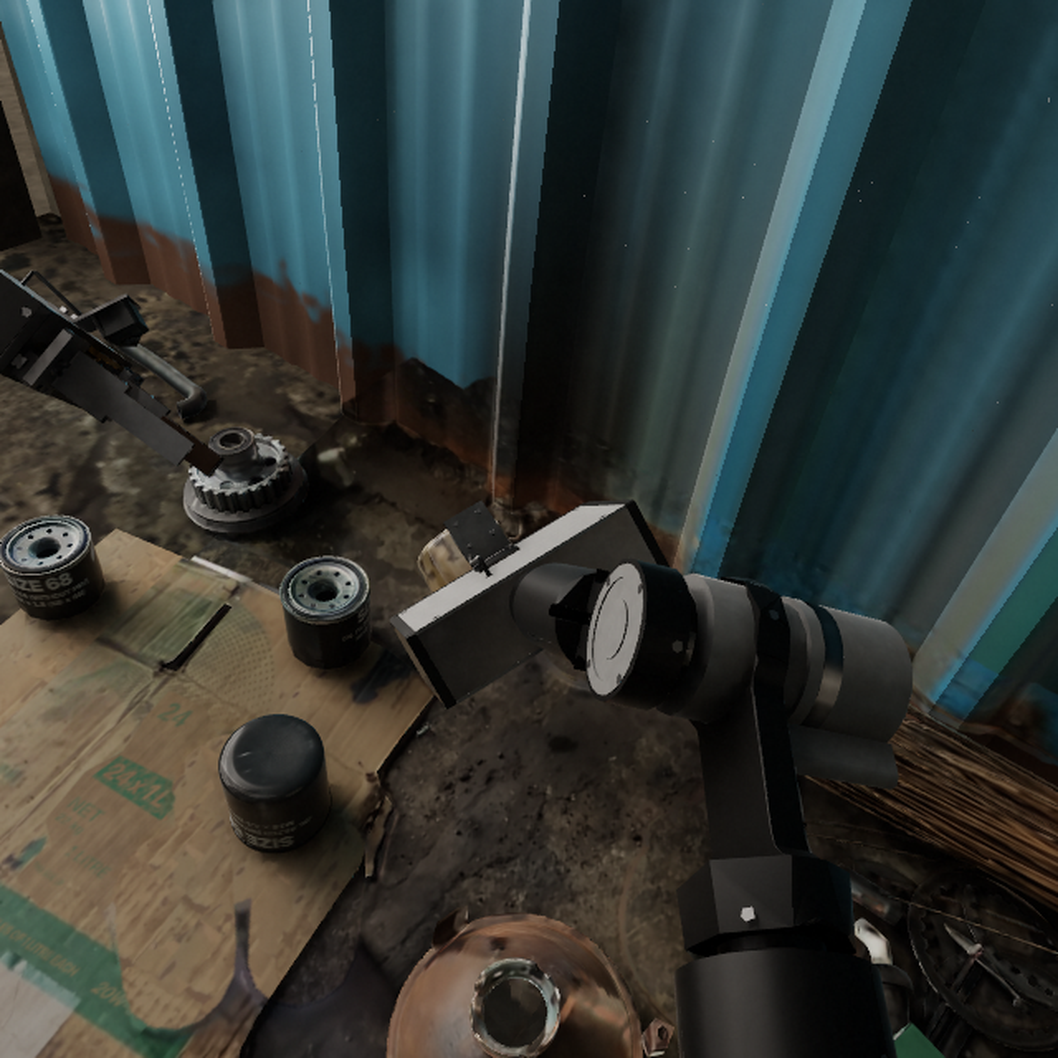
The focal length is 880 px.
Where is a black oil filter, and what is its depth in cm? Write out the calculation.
Pixel: (271, 799)
Opposite edges: (260, 717), (293, 849)
Size in pixels = √((293 - 260)² + (849 - 717)²) = 136 px
Actual size ≈ 9.1 cm
Distance = focal length · actual size / size in pixels = 880 · 9.1 / 136 = 58.9 cm
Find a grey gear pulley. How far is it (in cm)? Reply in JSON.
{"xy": [243, 505], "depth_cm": 78.3}
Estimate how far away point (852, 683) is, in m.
0.330
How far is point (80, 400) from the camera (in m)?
0.497
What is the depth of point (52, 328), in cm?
48.4
